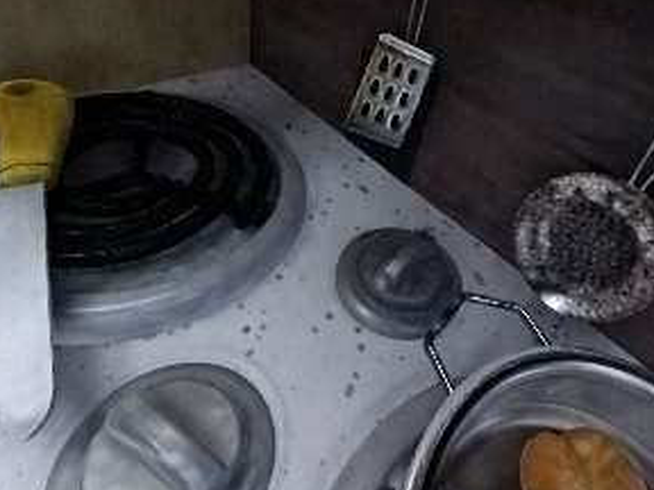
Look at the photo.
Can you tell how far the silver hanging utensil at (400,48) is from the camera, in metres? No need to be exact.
0.16 metres.

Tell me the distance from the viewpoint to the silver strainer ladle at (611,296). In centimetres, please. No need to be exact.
14 centimetres.

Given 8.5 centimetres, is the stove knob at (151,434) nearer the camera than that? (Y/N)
N.

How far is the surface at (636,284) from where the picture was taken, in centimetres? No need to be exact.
13 centimetres.

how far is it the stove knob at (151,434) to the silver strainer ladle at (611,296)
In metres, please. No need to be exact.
0.14 metres.

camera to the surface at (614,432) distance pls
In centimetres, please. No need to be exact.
12 centimetres.

